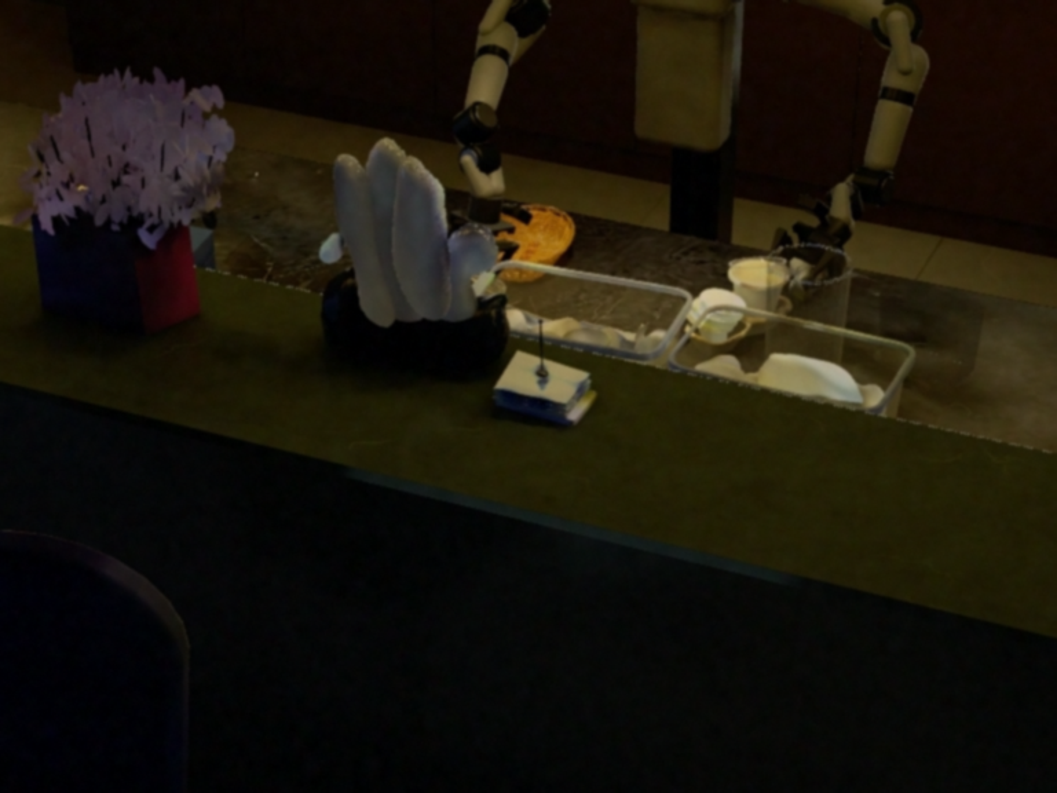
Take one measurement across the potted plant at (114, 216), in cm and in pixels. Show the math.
Actual span ≈ 38.9 cm
Edges: (94, 321), (140, 85)
Span in pixels = √((140 - 94)² + (321 - 85)²) = 240 px
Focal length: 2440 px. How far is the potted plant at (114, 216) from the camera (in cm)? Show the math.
Distance from the camera = focal length · actual span / span in pixels = 2440 · 38.9 / 240 = 395.5 cm
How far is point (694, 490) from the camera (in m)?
3.405
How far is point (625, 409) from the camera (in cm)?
359.5
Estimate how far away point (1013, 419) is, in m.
3.908
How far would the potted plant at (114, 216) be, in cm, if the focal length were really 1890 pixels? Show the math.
Distance from the camera = focal length · actual span / span in pixels = 1890 · 38.9 / 240 = 306.3 cm
